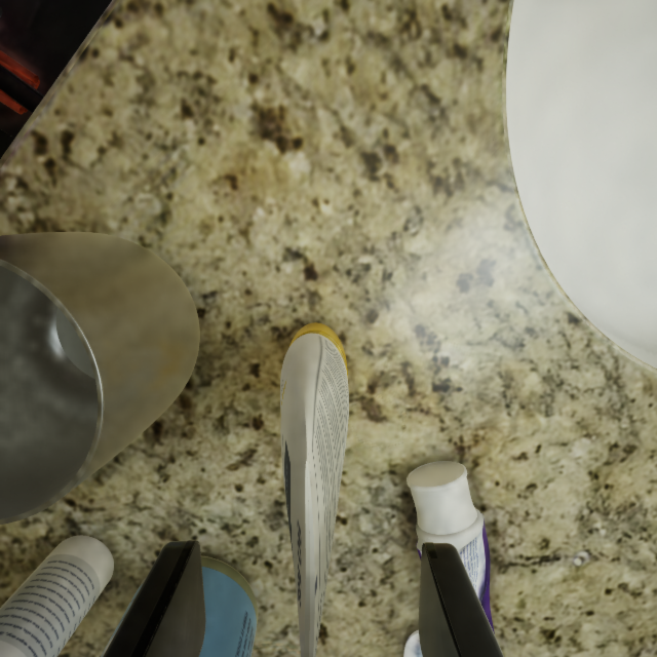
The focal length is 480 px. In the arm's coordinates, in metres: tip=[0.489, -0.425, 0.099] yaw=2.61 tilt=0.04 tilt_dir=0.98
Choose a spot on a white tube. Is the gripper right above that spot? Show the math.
White tube: pixel (307, 391)
Going straight down, the gripper lands at: (321, 389)
Offset right in the picture: about -0.001 m
Offset up in the picture: about 0.033 m
Picture right, in the arm's axes = (cos(yaw), sin(yaw)) = (cos(2.61), sin(2.61)) = (-0.862, 0.507)
Picture up, in the arm's axes = (-sin(yaw), cos(yaw)) = (-0.507, -0.862)
Move = offset right * picture right + offset up * picture up = -0.001 * (-0.862, 0.507) + 0.033 * (-0.507, -0.862) = (-0.016, -0.029) m
Goal = tip + move = (0.489, -0.425) + (-0.016, -0.029) = (0.473, -0.454) m
Distance to move = sqrt((-0.016)^2 + (-0.029)^2) = 0.033 m
Lined up (within 0.02 m)? 0.033 >= 0.02, so no
